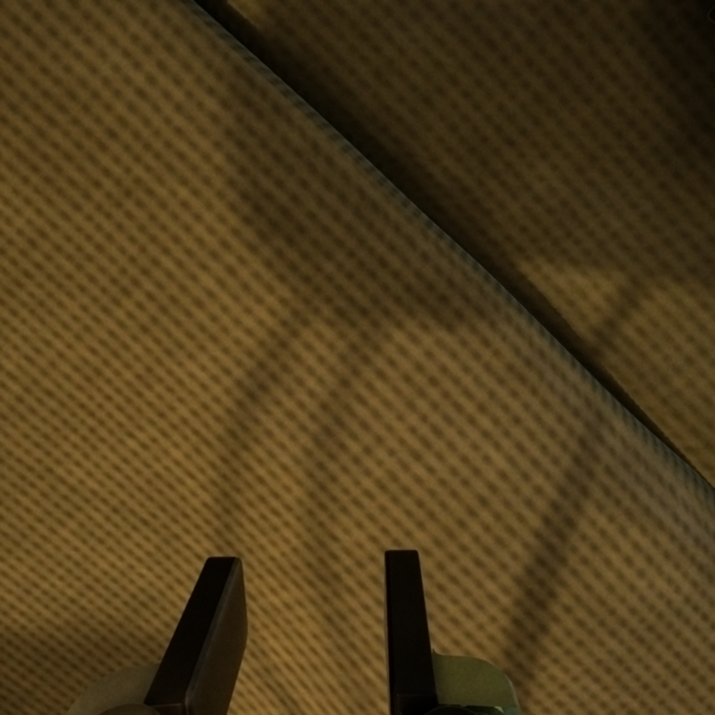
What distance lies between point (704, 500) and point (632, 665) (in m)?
0.066

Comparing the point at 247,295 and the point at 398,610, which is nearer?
the point at 398,610

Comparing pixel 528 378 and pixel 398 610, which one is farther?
pixel 528 378

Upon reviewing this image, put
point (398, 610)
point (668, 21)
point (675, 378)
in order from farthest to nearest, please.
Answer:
point (675, 378), point (668, 21), point (398, 610)

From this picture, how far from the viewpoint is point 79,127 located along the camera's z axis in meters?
0.187

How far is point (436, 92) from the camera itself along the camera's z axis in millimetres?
203

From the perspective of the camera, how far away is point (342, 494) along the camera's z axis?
205mm

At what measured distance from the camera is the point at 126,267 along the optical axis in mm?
199

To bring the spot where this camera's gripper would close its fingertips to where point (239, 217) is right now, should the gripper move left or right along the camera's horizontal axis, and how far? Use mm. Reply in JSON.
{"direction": "left", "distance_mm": 31}

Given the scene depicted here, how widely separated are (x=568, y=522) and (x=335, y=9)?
0.655 feet

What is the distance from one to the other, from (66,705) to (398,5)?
1.090ft

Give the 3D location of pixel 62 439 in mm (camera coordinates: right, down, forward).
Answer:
(-119, 33, 226)

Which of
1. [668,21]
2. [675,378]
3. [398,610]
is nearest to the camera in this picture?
[398,610]

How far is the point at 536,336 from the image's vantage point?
201 millimetres

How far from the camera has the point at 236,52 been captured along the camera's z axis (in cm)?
19.0

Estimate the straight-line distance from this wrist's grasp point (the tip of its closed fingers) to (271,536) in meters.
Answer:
0.104

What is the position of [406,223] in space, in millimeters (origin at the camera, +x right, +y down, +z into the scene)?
(17, -46, 193)

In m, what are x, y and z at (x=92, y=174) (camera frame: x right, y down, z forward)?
(-0.091, -0.063, 0.191)

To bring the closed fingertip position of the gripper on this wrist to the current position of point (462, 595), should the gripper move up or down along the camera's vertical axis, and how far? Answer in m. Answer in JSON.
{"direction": "down", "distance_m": 0.036}

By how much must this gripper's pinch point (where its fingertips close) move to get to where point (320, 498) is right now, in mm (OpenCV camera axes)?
(-4, 2, 88)

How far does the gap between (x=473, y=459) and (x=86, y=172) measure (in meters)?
0.167

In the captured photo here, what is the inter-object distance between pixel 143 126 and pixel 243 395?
97mm

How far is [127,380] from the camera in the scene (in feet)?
0.700

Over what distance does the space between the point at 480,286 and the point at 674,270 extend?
76 mm

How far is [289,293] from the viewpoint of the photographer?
0.638ft

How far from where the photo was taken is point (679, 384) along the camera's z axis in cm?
21.4
